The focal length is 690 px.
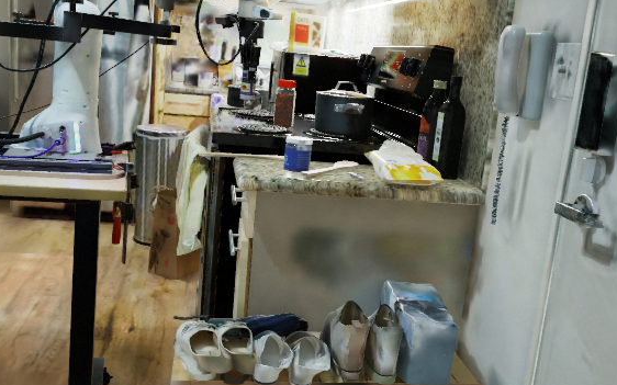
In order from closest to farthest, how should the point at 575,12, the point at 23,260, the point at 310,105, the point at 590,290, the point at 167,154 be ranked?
the point at 590,290 → the point at 575,12 → the point at 310,105 → the point at 23,260 → the point at 167,154

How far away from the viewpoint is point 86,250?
1715 millimetres

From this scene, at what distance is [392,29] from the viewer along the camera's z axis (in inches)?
104.54

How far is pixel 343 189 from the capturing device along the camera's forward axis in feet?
5.413

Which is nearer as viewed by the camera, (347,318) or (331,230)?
(347,318)

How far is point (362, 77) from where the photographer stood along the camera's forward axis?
2613mm

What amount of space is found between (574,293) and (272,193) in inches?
28.97

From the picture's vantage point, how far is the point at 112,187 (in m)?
1.611

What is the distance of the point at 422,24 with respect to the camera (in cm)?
228.7

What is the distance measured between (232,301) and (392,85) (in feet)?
2.736

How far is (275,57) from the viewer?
9.590 ft

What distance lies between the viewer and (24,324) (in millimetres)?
2758

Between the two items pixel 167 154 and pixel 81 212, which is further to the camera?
pixel 167 154

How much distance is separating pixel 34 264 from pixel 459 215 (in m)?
2.449

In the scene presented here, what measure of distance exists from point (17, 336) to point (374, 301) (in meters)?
1.570

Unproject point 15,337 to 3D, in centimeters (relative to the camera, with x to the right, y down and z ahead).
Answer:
(-111.1, 55.1, 263.5)

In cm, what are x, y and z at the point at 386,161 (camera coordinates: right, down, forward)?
(19.2, -7.5, 168.6)
